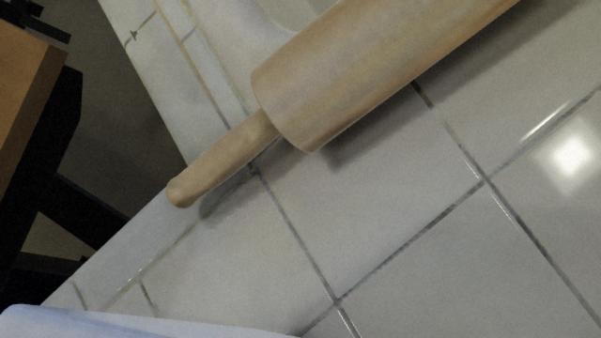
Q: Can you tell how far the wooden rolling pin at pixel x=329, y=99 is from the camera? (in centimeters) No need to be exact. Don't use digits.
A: Forty-eight centimetres.
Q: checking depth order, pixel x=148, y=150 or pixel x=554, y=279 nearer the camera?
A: Pixel x=554, y=279.
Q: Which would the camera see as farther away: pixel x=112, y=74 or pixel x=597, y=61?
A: Pixel x=112, y=74.
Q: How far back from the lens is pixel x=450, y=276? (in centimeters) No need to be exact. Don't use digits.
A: Forty-seven centimetres.
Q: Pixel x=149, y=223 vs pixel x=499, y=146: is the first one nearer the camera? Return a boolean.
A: False
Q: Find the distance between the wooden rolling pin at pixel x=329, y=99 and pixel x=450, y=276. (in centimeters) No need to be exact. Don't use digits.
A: Twelve centimetres.
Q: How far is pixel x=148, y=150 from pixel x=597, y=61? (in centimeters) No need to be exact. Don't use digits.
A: One hundred forty-seven centimetres.
